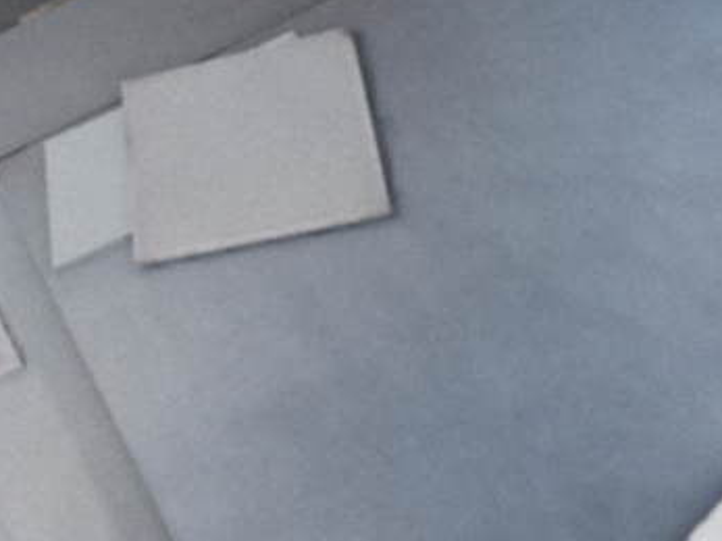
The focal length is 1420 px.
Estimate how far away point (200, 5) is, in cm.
124.3
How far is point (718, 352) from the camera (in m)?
0.913
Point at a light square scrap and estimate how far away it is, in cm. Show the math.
Pixel: (271, 134)
Opposite edges: (127, 173), (369, 120)
Apparent size = √((369 - 127)² + (173 - 120)²) = 248 px
Real size ≈ 19.3 cm
Distance = focal length · real size / apparent size = 1420 · 19.3 / 248 = 110.5 cm
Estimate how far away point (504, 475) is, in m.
0.888
